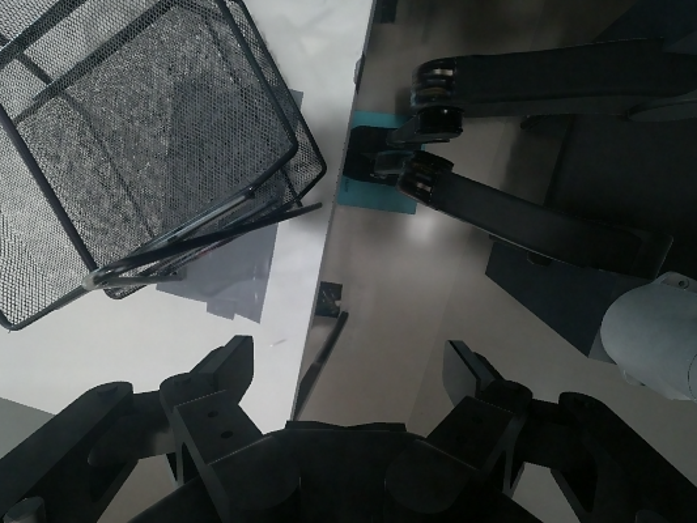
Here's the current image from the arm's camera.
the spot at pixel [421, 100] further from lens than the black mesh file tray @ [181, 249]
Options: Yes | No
Yes
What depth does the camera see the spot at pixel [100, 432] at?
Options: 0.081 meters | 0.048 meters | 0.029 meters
0.081 meters
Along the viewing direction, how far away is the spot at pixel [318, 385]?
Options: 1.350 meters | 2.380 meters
1.350 meters
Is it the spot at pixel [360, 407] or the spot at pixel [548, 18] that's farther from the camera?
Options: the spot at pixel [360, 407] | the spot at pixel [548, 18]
the spot at pixel [360, 407]
